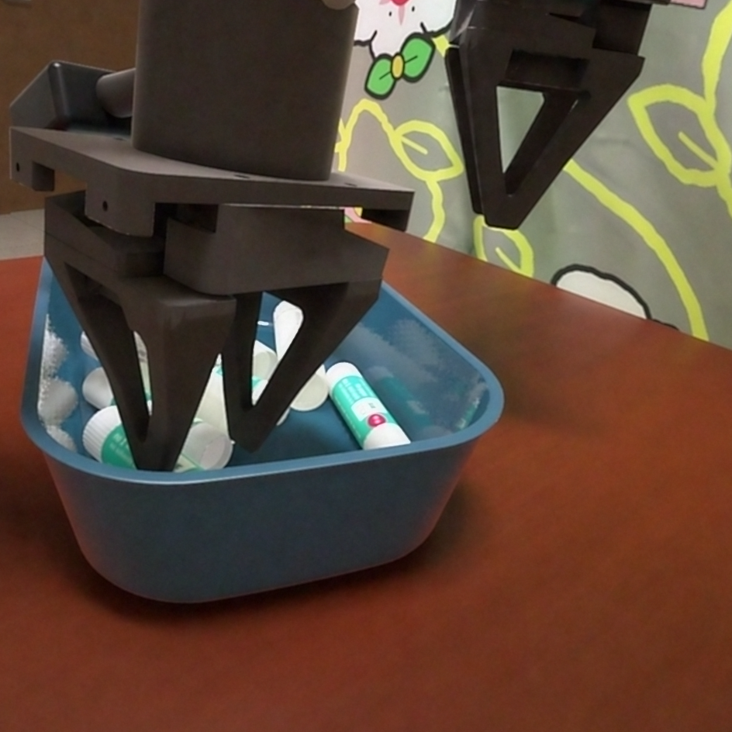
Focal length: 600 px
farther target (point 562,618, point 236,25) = point 562,618
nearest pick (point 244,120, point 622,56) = point 244,120
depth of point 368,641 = 194 millimeters
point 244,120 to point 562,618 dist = 189 millimeters
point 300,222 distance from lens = 159 millimeters
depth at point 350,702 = 176 millimeters
